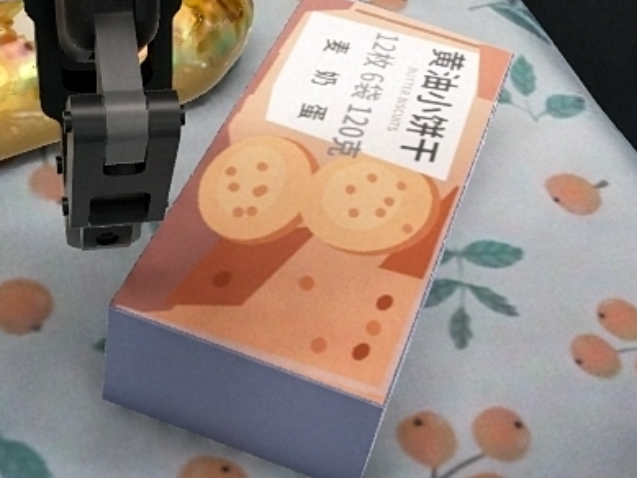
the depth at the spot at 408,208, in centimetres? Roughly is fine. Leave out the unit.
44

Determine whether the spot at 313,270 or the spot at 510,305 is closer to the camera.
spot at 313,270

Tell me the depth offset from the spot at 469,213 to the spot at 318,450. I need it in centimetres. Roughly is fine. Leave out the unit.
-11

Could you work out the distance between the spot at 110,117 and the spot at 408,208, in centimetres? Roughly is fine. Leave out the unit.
18

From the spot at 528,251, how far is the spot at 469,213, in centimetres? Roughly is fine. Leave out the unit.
3

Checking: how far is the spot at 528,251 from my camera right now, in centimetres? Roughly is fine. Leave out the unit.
51

